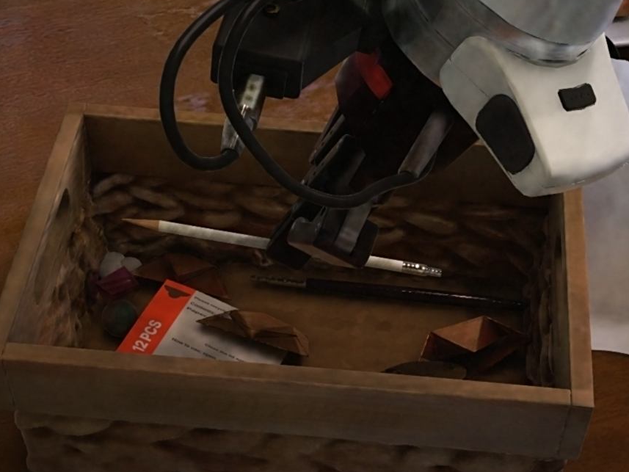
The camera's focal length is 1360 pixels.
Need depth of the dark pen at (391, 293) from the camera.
32.9 inches.
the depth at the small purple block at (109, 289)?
32.1 inches.
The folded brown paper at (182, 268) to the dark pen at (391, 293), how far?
5.1 inches.
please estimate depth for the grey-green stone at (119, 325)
31.8 inches.
